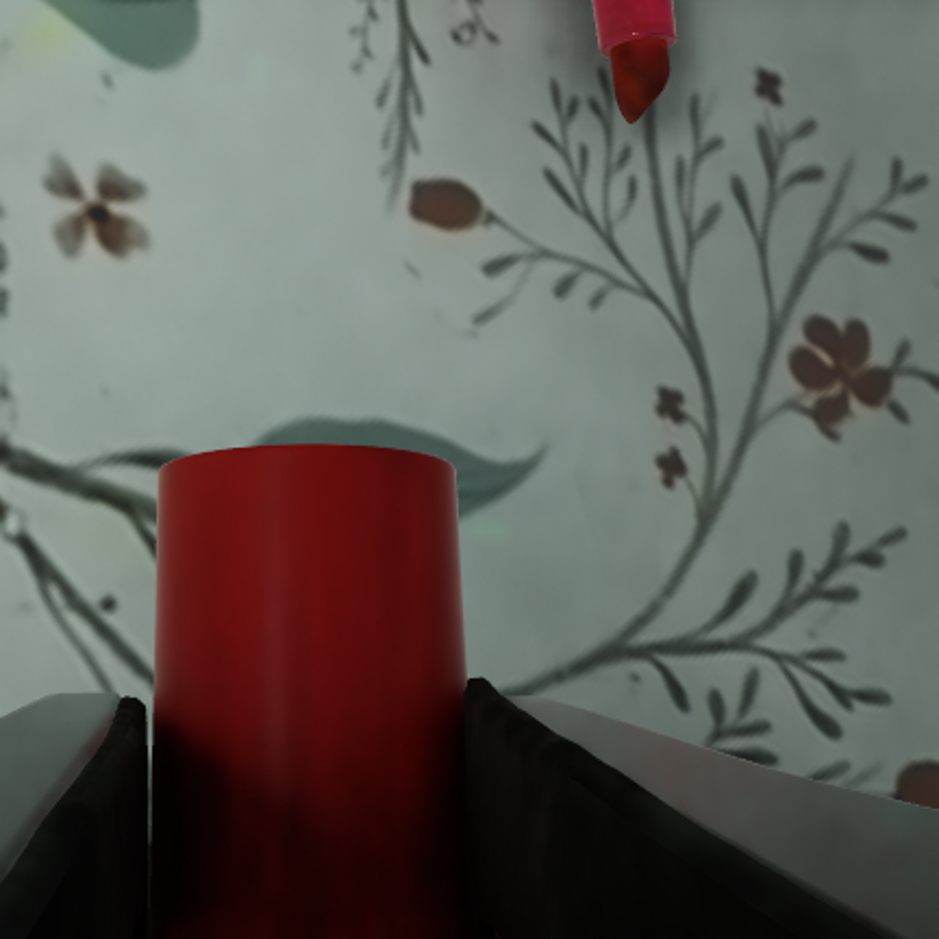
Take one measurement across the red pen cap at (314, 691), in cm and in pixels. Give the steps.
Physical size ≈ 1.5 cm
Opposite edges: (154, 691), (462, 691)
Size in pixels = 462 - 154 = 308 px
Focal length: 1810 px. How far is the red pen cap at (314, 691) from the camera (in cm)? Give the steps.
Distance = focal length · physical size / size in pixels = 1810 · 1.5 / 308 = 8.8 cm
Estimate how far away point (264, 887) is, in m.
0.084
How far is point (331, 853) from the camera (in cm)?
8.4
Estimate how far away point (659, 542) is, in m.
0.192
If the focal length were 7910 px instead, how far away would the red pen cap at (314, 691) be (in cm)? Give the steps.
Distance = focal length · physical size / size in pixels = 7910 · 1.5 / 308 = 38.5 cm
